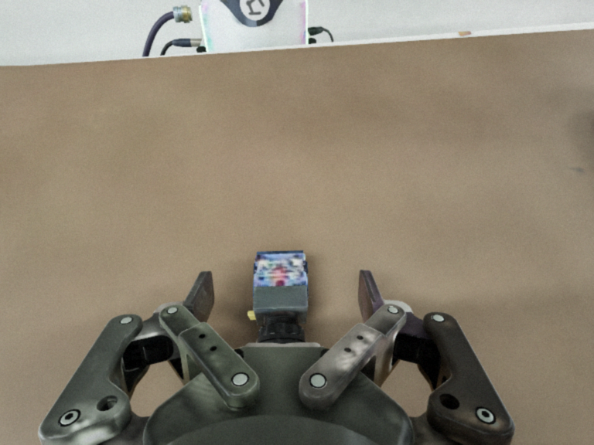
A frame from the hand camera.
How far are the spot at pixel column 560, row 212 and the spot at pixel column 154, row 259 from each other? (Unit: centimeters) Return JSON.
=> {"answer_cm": 31.4}
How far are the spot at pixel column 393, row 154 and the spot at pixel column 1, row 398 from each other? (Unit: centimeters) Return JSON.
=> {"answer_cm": 32.1}
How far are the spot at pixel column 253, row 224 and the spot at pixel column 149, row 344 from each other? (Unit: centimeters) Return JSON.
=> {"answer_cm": 13.0}
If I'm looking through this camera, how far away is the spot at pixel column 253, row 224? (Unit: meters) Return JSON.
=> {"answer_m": 0.262}
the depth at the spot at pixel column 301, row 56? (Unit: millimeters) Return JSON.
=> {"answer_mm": 372}
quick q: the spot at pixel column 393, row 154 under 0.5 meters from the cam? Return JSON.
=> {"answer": true}
